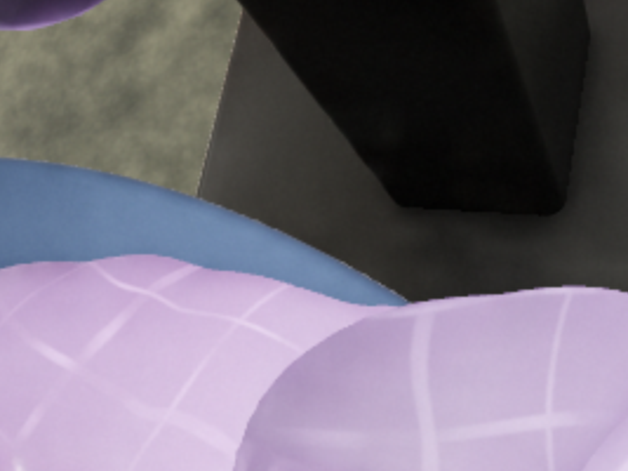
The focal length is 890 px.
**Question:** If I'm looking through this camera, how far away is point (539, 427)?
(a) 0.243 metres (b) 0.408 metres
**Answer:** a

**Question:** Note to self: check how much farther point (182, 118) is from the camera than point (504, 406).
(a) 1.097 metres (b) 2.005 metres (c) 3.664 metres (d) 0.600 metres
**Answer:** a

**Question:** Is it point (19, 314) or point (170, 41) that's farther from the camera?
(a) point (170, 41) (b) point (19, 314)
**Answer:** a

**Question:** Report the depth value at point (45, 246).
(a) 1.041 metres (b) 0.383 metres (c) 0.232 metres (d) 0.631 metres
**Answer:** b

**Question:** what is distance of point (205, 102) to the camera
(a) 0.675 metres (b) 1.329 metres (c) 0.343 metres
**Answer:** b

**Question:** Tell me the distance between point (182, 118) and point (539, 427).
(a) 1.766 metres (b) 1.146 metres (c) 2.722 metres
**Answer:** b

